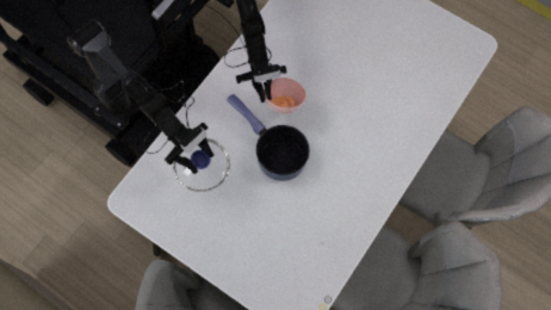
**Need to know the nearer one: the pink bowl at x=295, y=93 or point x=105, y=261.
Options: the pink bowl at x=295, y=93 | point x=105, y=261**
the pink bowl at x=295, y=93

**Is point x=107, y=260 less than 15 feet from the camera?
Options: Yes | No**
Yes

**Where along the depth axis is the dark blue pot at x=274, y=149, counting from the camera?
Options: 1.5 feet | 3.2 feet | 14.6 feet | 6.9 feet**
6.9 feet

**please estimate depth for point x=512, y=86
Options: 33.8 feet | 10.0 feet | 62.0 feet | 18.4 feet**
10.0 feet

